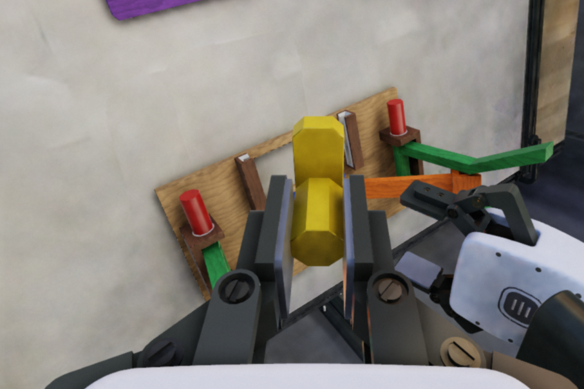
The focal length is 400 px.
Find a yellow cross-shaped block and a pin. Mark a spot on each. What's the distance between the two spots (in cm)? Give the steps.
Yellow cross-shaped block: at (322, 180), depth: about 14.6 cm
Pin: at (192, 201), depth: about 35.8 cm
Difference across the image: about 12.6 cm
Depth difference = 35.8 - 14.6 = 21.2 cm
Straight-line distance = sqrt(difference across the image^2 + depth difference^2) = sqrt(12.6^2 + 21.2^2) = 24.7 cm
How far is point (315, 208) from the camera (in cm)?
13.4
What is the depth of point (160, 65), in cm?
34.7
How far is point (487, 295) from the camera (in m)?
0.314
